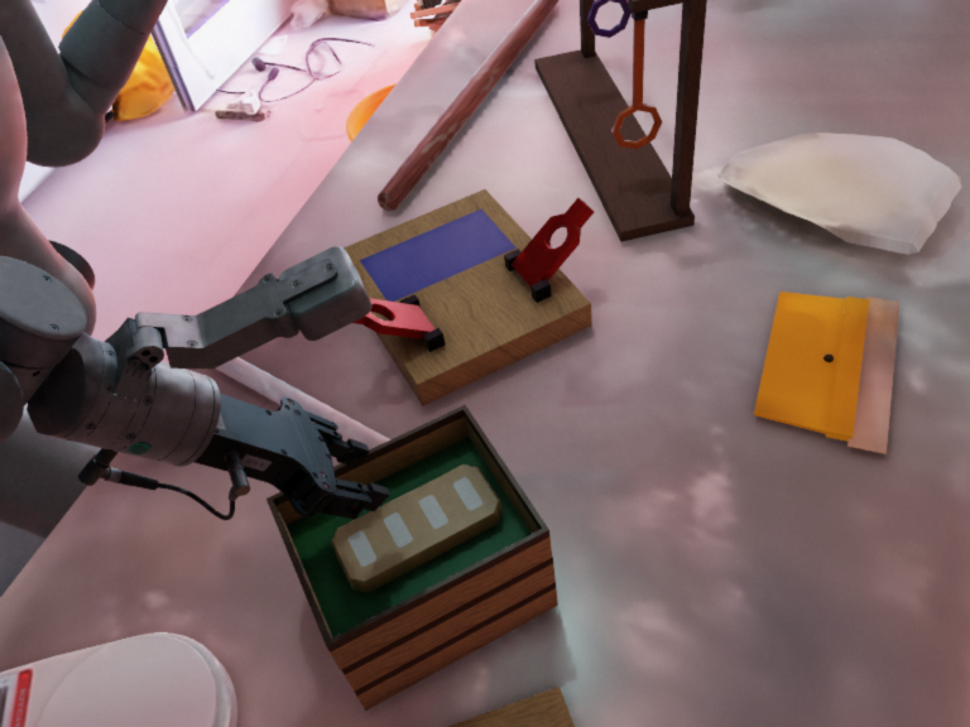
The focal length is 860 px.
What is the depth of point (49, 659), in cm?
70.6
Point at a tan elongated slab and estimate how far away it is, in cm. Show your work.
Position in the image: (404, 544)
Opposite edges: (341, 566), (492, 489)
Size in the image = √((492 − 341)² + (566 − 489)²) = 169 px
Physical size ≈ 12.7 cm
Distance = focal length × physical size ÷ size in the image = 860 × 12.7 ÷ 169 = 64.6 cm
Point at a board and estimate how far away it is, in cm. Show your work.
Position in the image: (486, 301)
Opposite edges: (374, 330), (578, 245)
Size in the image = √((578 − 374)² + (330 − 245)²) = 221 px
Physical size ≈ 22.7 cm
Distance = focal length × physical size ÷ size in the image = 860 × 22.7 ÷ 221 = 88.3 cm
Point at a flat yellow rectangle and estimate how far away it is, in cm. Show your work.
Position in the image: (834, 342)
Opposite edges: (765, 358), (892, 377)
Size in the image = √((892 − 765)² + (377 − 358)²) = 128 px
Physical size ≈ 11.7 cm
Distance = focal length × physical size ÷ size in the image = 860 × 11.7 ÷ 128 = 78.6 cm
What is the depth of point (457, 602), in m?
0.62
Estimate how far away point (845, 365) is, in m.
0.83
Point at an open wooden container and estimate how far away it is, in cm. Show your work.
Position in the image: (476, 607)
Opposite edges: (347, 680), (554, 570)
Size in the image = √((554 − 347)² + (680 − 570)²) = 234 px
Physical size ≈ 17.2 cm
Distance = focal length × physical size ÷ size in the image = 860 × 17.2 ÷ 234 = 63.2 cm
